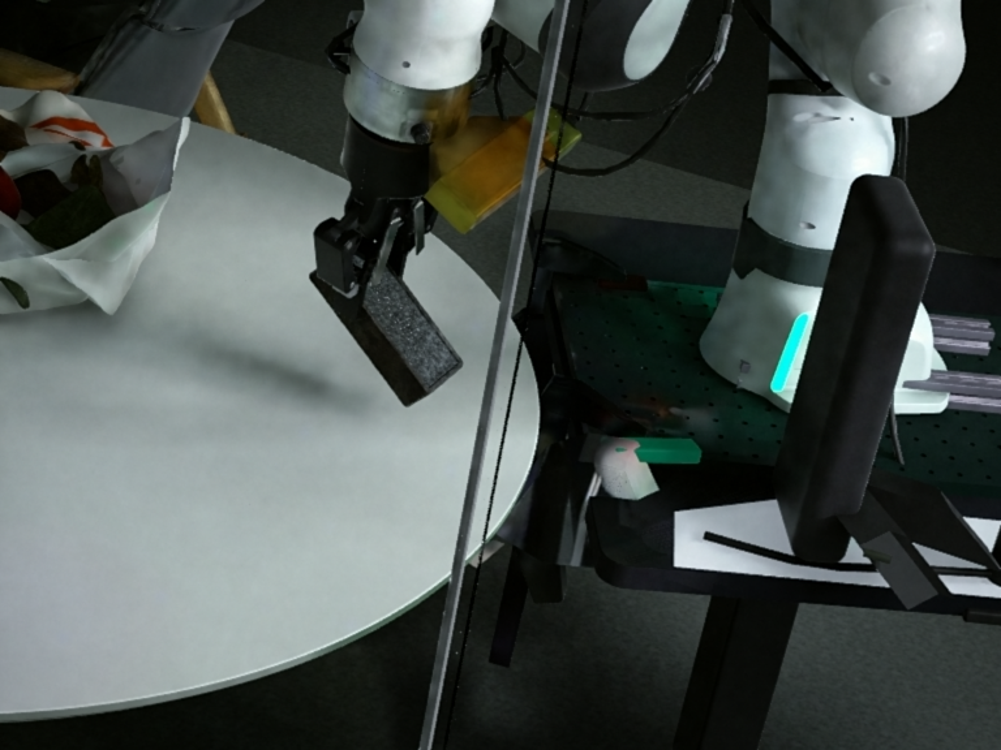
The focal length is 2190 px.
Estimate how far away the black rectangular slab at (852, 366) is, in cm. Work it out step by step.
Physical span ~ 30.2 cm
Edge pixels: (801, 558), (902, 181)
Apparent span = sqrt((902 - 801)**2 + (558 - 181)**2) = 390 px
Depth = focal length * physical span / apparent span = 2190 * 30.2 / 390 = 169.6 cm
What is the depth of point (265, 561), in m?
1.493
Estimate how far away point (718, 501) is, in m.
1.769
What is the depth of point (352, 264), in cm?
155.7
